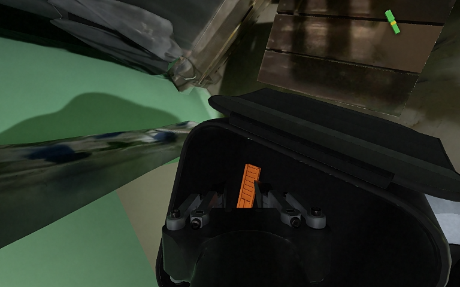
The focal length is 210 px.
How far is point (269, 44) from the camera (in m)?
0.566
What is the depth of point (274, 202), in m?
0.142
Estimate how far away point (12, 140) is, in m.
0.392
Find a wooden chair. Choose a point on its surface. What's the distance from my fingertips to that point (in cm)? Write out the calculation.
Where the fingertips would meet: pixel (240, 183), depth ≈ 23.2 cm
Wooden chair: pixel (336, 23), depth ≈ 48.0 cm
Ahead = object depth - fingertip depth = 48.0 - 23.2 = 24.8 cm
Right of the fingertips ≈ 23.1 cm
Down from the fingertips ≈ -31.9 cm
Total distance = √(ahead² + right² + down²) = √(24.8² + 23.1² + (-31.9)²) = 46.5 cm
